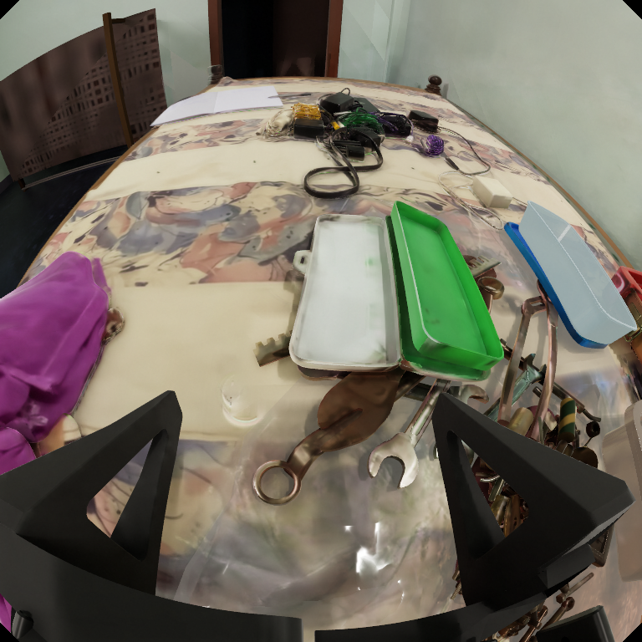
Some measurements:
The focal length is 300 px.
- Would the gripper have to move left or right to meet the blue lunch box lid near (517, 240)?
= right
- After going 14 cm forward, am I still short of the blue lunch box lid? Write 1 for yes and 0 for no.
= 1
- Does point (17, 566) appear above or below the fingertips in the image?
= below
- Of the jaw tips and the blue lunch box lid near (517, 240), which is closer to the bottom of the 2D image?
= the jaw tips
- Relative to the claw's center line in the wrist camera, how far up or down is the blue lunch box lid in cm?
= 1.4 up
